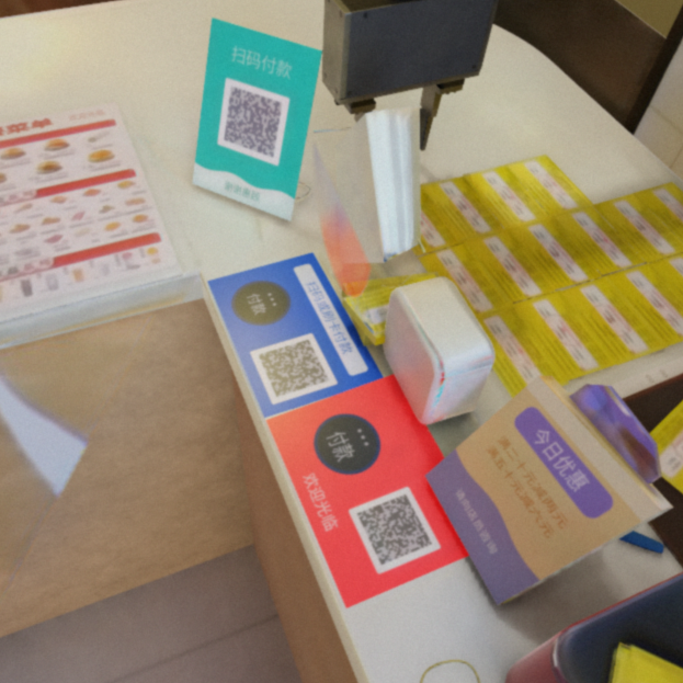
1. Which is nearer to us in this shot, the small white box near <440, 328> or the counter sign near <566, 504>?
the counter sign
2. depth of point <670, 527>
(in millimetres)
about 475mm
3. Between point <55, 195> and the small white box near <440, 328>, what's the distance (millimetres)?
about 435mm
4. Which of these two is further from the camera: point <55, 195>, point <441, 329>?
point <55, 195>
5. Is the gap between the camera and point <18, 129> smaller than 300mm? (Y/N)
N
